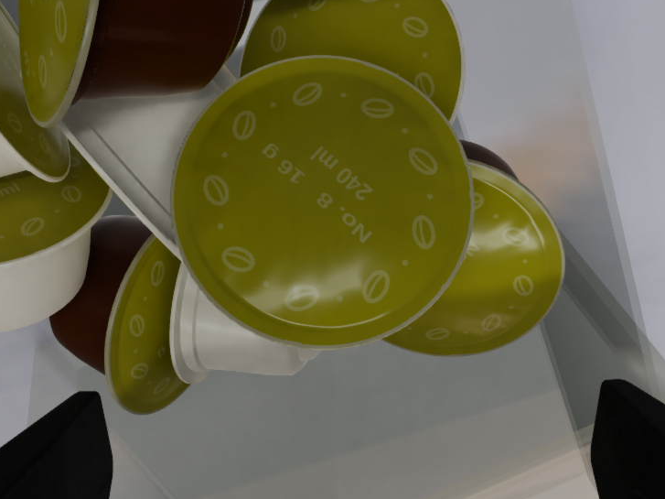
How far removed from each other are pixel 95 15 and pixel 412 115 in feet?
0.210

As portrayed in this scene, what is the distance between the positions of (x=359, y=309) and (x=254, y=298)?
0.061 ft

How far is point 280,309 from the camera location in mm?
148

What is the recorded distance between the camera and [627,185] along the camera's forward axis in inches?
10.96

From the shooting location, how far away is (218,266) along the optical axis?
15.0 centimetres

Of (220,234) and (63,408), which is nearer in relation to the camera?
(63,408)

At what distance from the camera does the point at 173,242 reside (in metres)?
0.164

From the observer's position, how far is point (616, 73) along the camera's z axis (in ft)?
0.825

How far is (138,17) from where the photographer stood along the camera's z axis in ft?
0.410

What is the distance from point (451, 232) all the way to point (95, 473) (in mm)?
76

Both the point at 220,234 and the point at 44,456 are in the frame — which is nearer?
the point at 44,456

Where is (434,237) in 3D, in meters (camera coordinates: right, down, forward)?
(0.019, -0.002, 0.152)

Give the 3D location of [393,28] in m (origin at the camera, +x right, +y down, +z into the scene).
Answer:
(0.014, -0.050, 0.185)

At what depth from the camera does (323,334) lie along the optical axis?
14.8 cm

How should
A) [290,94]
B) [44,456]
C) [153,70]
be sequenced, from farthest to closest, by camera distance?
[290,94], [153,70], [44,456]

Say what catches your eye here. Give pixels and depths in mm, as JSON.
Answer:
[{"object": "green-lidded pod", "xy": [291, 216], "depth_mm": 149}]

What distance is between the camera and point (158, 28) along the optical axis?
0.128 meters

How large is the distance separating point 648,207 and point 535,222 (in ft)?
0.402
